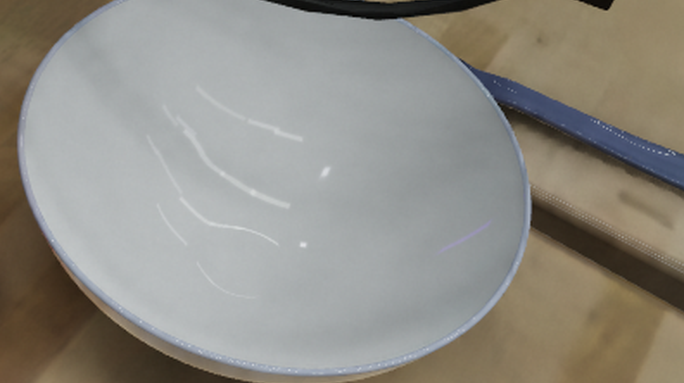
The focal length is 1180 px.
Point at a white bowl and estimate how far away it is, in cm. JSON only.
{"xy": [272, 195], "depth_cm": 47.0}
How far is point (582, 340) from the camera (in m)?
0.470
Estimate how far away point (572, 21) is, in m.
0.583
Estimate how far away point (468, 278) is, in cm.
40.5
